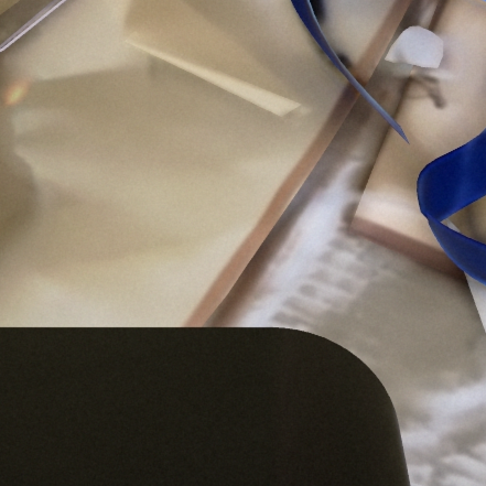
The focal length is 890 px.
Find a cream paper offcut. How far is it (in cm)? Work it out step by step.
Location: (288, 105)
Edge pixels: (126, 38), (290, 110)
Size in pixels = sqrt((290 - 126)^2 + (110 - 38)^2) = 179 px
Real size: about 7.2 cm
Distance = focal length * real size / size in pixels = 890 * 7.2 / 179 = 35.8 cm
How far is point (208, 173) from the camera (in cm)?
32.4
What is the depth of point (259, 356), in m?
0.037
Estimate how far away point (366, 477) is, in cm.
3.1
